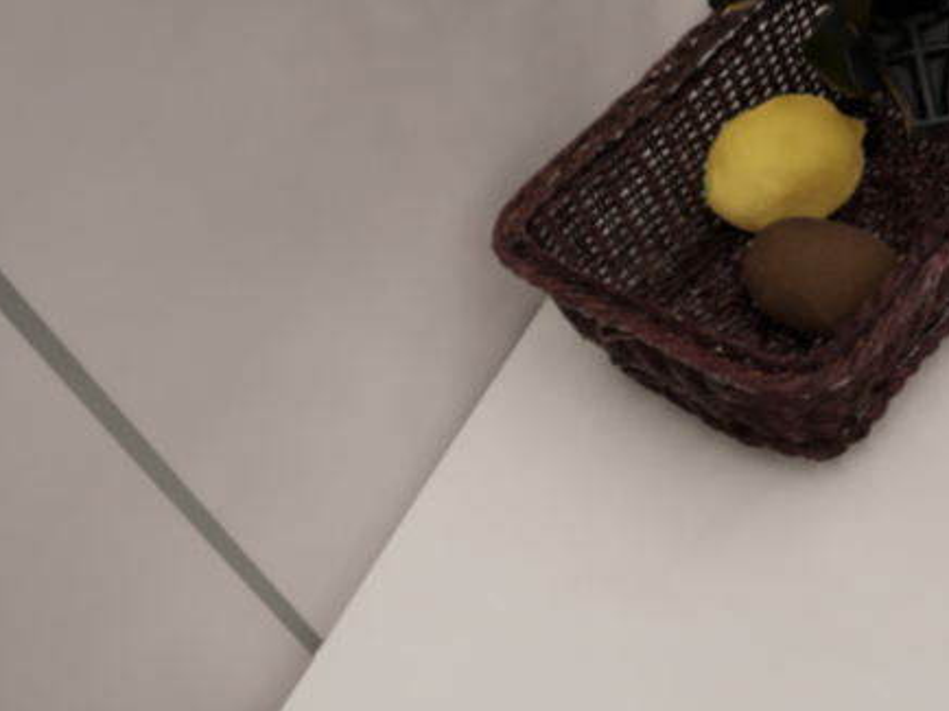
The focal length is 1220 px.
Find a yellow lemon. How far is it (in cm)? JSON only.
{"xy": [803, 149], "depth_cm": 60.8}
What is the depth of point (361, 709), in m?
0.528
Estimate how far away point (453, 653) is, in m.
0.537
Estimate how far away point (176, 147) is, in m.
0.422
